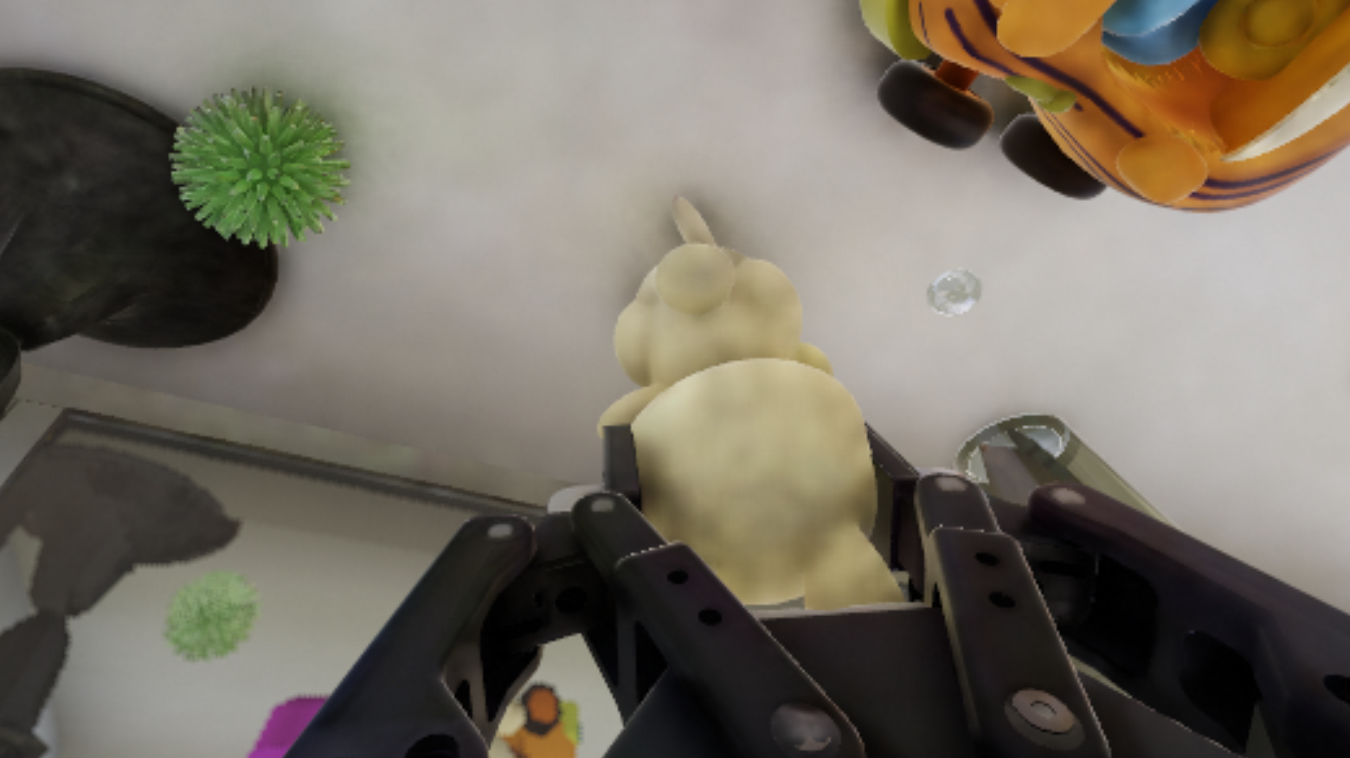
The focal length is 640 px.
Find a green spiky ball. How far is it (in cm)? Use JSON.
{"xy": [266, 157], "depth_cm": 15.2}
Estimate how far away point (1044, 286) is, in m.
0.23
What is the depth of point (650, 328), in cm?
18.6
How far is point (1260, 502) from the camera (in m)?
0.33
